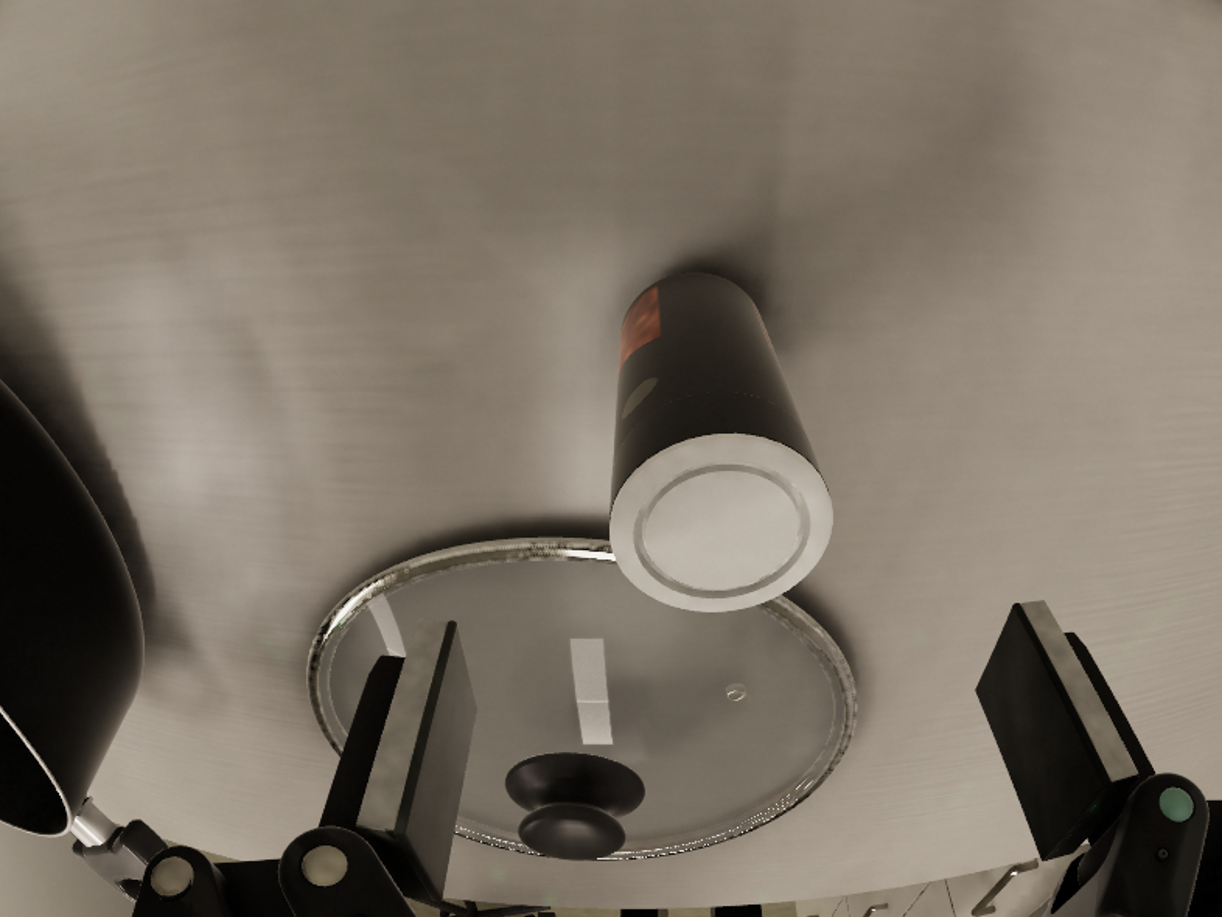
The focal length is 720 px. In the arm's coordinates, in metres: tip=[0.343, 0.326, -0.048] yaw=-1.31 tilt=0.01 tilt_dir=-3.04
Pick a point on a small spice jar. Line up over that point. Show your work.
Small spice jar: pixel (717, 338)
Going straight down, the gripper lands at: (725, 550)
Gap right in the image ≈ 0.000 m
Gap up in the image ≈ 0.024 m
Image right, in the arm's axes = (cos(yaw), sin(yaw)) = (cos(-1.31), sin(-1.31)) = (0.258, -0.966)
Image up, in the arm's axes = (-sin(yaw), cos(yaw)) = (0.966, 0.258)
Move = gap right × image right + gap up × image up = 0.000 × (0.258, -0.966) + 0.024 × (0.966, 0.258) = (0.023, 0.006) m
New position = tip + move = (0.343, 0.326) + (0.023, 0.006) = (0.366, 0.332) m
Length of the move = √(0.023² + 0.006²) = 0.024 m
Lined up before the move (within 0.02 m)? 0.024 ≥ 0.02, so no
